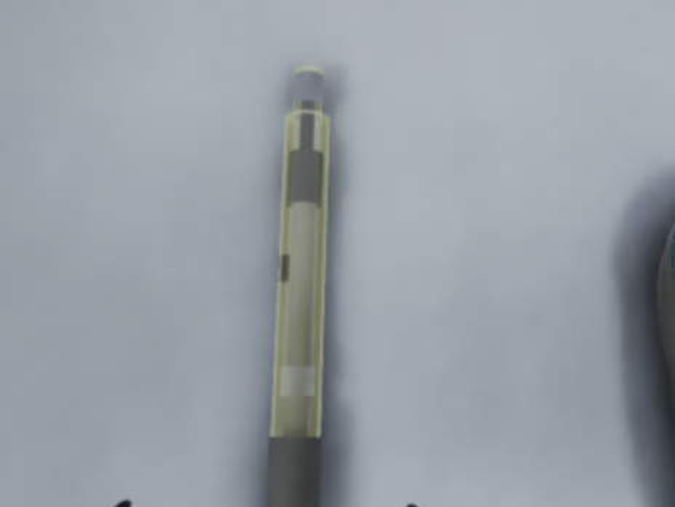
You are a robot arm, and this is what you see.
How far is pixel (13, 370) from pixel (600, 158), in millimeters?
The actual distance between pixel (13, 370) and pixel (600, 158) is close to 133 mm.
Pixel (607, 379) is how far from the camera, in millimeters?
Measured from the camera, pixel (607, 379) is 170 mm away.
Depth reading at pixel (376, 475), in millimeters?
The range from the camera to pixel (376, 475) is 166 mm.
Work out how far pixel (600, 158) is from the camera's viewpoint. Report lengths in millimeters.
The camera is separated from pixel (600, 158) by 181 mm.
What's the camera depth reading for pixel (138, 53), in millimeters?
The distance between the camera and pixel (138, 53) comes out to 188 mm.
